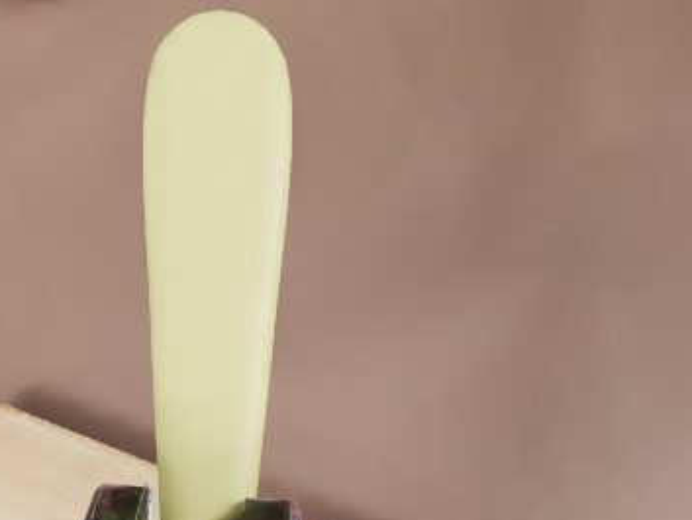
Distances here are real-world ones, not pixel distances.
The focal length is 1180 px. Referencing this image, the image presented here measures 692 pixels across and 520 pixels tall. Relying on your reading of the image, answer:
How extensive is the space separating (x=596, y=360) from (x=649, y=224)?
0.139ft

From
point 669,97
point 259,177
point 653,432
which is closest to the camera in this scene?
point 259,177

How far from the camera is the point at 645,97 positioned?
0.351 metres

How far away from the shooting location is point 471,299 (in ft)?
1.099

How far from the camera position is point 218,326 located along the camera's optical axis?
16.6cm

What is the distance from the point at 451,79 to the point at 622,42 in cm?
5.2

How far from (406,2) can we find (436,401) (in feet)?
0.390

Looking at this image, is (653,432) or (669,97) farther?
(669,97)

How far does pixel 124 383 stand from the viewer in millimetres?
326

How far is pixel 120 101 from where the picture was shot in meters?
0.344

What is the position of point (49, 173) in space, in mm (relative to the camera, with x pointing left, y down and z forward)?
(85, -25, 338)

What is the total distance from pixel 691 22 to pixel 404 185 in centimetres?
10.0

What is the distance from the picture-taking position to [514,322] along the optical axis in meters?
0.334

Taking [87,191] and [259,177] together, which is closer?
[259,177]

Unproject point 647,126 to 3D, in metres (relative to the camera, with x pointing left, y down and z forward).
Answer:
(-0.088, -0.039, 0.349)

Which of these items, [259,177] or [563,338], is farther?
[563,338]

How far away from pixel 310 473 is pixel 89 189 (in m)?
0.103

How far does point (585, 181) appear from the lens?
0.344 metres

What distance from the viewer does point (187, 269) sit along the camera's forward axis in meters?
0.168

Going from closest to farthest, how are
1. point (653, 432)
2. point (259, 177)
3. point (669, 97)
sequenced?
point (259, 177) → point (653, 432) → point (669, 97)

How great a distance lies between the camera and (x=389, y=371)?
1.081ft

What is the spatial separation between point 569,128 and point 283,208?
0.192 m

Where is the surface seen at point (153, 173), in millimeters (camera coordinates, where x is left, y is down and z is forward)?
(28, -13, 173)
